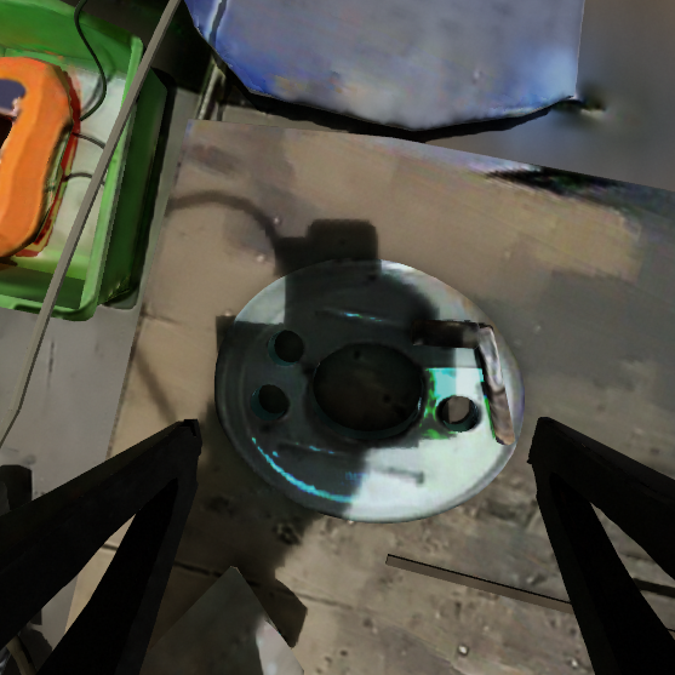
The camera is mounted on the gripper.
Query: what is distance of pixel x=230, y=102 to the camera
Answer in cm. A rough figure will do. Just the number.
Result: 48
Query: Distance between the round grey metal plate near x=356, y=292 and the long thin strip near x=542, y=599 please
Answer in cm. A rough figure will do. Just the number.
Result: 24
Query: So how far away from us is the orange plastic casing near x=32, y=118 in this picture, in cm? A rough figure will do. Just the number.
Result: 45
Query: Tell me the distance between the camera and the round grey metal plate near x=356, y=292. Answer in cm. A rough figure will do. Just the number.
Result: 22
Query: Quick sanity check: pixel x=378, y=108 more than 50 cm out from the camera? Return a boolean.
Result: false
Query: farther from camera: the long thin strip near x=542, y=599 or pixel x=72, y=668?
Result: long thin strip near x=542, y=599
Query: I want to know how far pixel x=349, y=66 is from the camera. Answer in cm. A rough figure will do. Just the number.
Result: 38
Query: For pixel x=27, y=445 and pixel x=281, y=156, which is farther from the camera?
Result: pixel x=27, y=445
